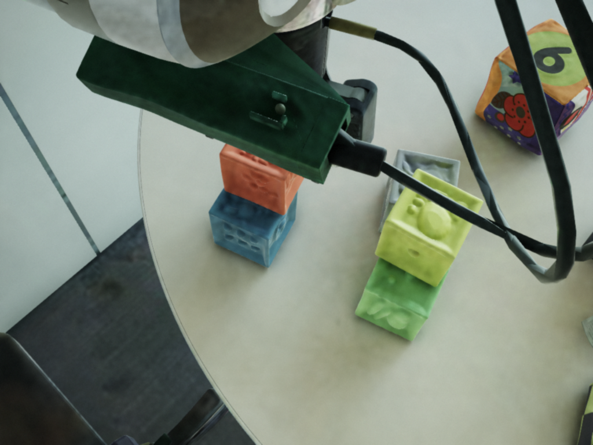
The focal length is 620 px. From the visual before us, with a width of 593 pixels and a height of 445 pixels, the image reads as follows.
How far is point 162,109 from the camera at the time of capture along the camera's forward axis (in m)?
0.303

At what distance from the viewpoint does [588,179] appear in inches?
23.23

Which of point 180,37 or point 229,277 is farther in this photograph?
point 229,277

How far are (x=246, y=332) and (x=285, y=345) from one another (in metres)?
0.033

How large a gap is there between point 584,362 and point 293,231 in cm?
26.5

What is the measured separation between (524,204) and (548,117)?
45.1cm

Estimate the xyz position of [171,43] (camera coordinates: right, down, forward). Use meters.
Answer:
(-0.039, -0.056, 0.193)

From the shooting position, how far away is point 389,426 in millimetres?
478

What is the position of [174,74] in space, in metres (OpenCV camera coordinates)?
(-0.059, -0.071, 0.298)

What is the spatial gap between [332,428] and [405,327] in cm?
9.8

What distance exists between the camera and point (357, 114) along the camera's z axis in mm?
379

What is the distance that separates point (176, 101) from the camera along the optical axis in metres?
0.296

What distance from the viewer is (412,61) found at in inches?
25.58

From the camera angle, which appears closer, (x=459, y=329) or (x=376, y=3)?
(x=459, y=329)

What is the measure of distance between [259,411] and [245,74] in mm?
285

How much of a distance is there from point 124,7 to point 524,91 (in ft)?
0.384

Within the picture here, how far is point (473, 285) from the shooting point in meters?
0.535

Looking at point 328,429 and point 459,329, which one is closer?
point 328,429

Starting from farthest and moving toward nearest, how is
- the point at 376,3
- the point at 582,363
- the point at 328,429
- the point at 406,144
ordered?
the point at 376,3, the point at 406,144, the point at 582,363, the point at 328,429

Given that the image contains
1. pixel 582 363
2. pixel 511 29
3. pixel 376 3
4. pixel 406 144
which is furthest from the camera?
pixel 376 3

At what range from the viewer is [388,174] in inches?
11.48

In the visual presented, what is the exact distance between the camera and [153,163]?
580 mm

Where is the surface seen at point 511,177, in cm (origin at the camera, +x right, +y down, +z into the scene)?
(20.4, -4.3, 58.8)
